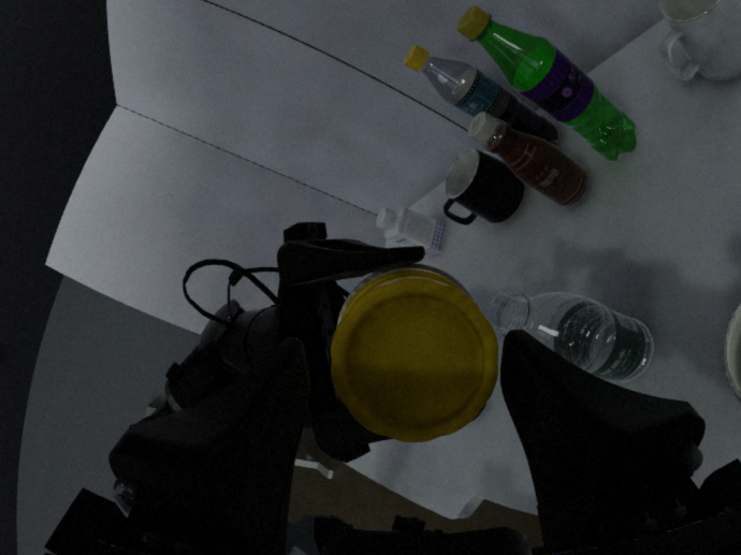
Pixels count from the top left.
Does the brown bottle at pixel x=537, y=164 appear on the right-hand side relative to the gripper?
Answer:
Yes
tool tip to the green soda bottle at pixel x=540, y=82, distance please
Answer:
The green soda bottle at pixel x=540, y=82 is 28.9 cm away.
In the approach direction, what's the distance between the fingertips and the black mug at pixel x=485, y=183?
Answer:
Approx. 39.3 cm.
How far are the pincers' tips from the spot at x=739, y=162?
Answer:
It's 34.5 cm.
How deep is the brown bottle at pixel x=537, y=164 relative to the fingertips, in the gripper's pointing direction?
Answer:
It's 28.0 cm.
Please tell me the depth of the spot at x=674, y=207 as seen from the camera.
Answer:
Approximately 30.0 cm.
Tell me the sideways offset of the black mug at pixel x=485, y=183 relative to the end effector.
Answer:
Roughly 12.3 cm to the right.
